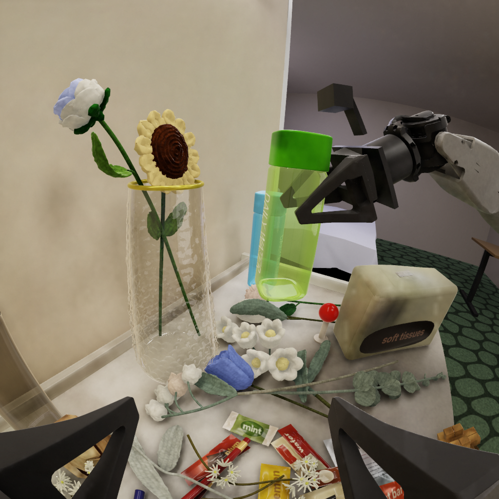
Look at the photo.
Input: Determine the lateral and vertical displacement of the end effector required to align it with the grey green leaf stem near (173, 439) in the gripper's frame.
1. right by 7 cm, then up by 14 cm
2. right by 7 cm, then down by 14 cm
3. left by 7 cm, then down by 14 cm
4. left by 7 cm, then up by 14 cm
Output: 3
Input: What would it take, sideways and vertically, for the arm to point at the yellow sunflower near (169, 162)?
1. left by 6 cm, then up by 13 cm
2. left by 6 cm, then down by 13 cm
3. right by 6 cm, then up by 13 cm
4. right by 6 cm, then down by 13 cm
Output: 1
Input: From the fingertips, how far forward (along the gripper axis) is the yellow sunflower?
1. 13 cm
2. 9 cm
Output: 1
